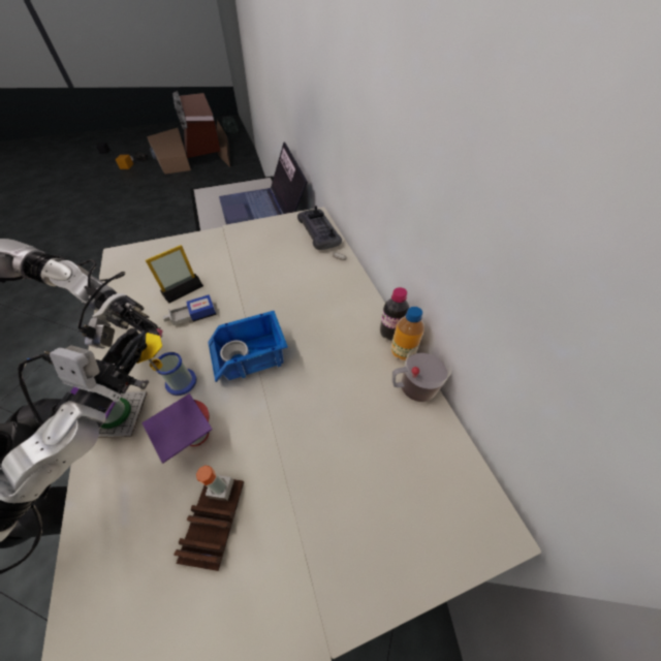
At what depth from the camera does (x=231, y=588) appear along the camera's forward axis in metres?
0.518

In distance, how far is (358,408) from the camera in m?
0.718

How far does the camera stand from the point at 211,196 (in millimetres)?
1699

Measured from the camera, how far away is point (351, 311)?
2.970ft

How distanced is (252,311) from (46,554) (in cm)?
121.5

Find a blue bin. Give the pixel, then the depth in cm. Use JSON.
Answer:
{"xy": [259, 327], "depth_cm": 81.4}

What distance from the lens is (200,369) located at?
0.782 m

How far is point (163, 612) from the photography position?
1.637ft

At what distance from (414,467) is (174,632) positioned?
18.60 inches

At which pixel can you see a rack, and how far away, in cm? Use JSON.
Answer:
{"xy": [213, 511], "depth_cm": 56.1}

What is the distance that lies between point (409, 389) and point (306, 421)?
23.9 cm

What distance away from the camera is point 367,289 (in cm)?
96.2

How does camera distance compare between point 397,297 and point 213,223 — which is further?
point 213,223

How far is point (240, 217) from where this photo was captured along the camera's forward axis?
1.541 meters

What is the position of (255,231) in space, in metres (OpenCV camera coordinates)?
(-0.270, -0.356, 1.150)

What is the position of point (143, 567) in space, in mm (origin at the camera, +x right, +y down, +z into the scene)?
(-315, 398, 535)

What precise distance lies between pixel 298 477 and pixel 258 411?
17.0cm

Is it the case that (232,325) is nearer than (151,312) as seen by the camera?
Yes

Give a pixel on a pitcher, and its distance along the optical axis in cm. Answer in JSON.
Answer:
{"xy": [426, 385], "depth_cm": 66.0}

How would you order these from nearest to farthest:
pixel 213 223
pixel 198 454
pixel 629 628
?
pixel 629 628 → pixel 198 454 → pixel 213 223
